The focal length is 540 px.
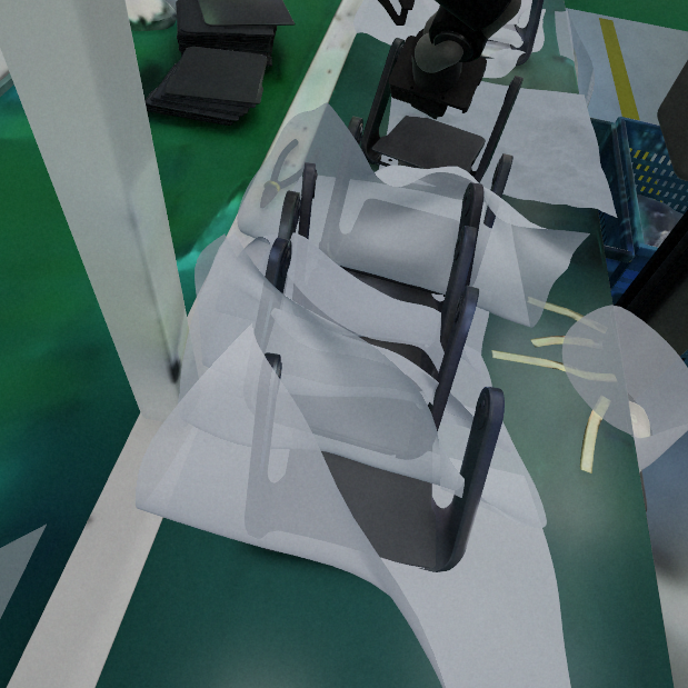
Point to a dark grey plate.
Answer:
[442,140]

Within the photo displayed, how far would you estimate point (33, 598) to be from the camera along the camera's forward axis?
405 mm

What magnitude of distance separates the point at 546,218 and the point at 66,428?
62.4 centimetres

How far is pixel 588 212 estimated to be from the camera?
2.451 feet

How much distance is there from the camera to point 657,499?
1.313 metres

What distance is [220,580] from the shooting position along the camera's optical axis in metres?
0.417

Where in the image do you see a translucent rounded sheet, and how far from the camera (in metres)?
(605,350), 0.595 metres

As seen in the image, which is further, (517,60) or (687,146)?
(517,60)

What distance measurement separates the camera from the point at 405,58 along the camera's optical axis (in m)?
0.657

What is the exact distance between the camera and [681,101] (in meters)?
0.705

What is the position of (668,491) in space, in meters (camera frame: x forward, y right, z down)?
(1.328, 0.796, 0.363)

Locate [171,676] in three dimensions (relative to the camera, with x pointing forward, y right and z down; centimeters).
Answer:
(37.6, -12.0, 23.1)

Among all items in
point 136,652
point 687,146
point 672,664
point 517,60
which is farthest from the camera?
point 672,664

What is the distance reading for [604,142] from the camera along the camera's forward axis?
4.991ft

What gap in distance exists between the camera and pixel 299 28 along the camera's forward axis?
3.323 feet

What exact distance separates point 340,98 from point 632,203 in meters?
0.806

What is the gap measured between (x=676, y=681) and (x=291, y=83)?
134.0 cm

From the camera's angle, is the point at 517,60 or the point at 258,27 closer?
the point at 258,27

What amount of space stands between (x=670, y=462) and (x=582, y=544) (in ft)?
3.666
